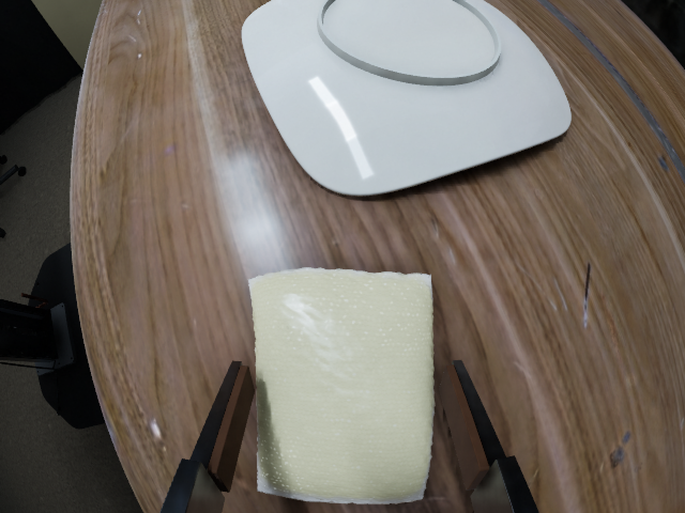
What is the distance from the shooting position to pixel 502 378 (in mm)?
138

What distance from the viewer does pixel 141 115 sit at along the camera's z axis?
7.12 inches

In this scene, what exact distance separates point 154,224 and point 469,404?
0.17 m

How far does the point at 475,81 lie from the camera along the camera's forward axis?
0.16 meters

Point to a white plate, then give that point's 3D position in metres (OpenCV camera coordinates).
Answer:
[439,106], at (0.051, -0.079, 0.156)

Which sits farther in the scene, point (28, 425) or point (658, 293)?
point (28, 425)

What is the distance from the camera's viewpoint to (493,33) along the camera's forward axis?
0.17 metres

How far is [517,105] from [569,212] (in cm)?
7.1

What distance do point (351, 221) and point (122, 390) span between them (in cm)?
14.9

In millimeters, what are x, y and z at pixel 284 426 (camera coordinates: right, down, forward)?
(-23, 68, 118)

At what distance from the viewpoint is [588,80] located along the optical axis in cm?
19.7

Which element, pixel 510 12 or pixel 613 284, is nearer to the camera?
pixel 613 284

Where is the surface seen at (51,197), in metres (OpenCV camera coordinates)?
(-1.415, -0.289, 1.138)

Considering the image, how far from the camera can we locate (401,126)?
155 millimetres

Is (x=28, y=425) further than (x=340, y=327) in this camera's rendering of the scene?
Yes

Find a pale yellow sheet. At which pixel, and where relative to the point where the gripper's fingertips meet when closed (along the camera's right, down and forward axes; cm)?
(353, 336), offset (0.2, -1.6, 0.7)

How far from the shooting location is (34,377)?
909 millimetres

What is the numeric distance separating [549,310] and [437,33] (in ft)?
0.58

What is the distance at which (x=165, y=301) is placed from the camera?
148 mm
